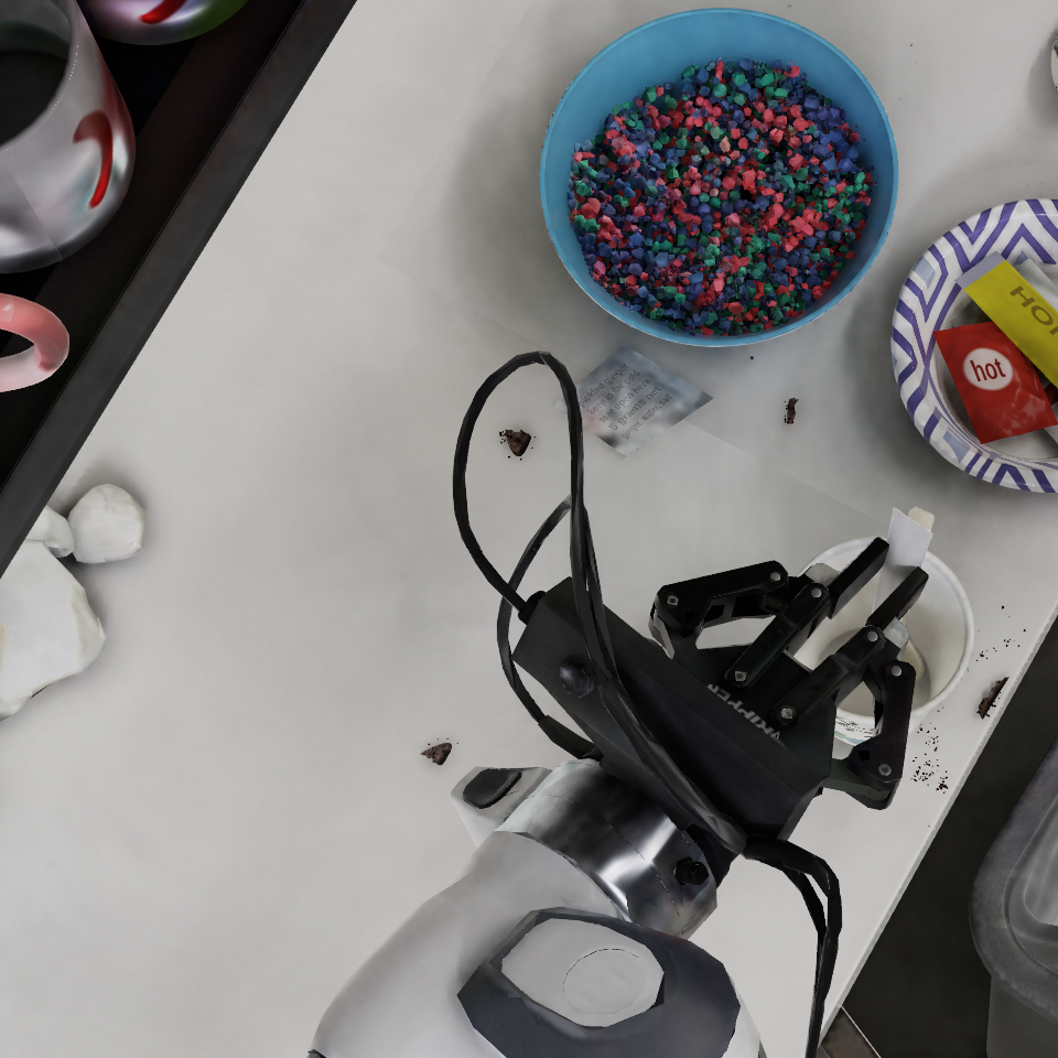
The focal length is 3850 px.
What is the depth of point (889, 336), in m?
1.912
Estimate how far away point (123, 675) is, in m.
1.893
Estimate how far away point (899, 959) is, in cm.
269.3
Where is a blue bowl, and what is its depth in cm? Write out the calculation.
Pixel: (832, 79)
Opposite edges: (539, 177), (899, 177)
Apparent size = 899 - 539 = 360 px
Physical size ~ 17.6 cm
Depth = focal length * physical size / apparent size = 3850 * 17.6 / 360 = 188.2 cm
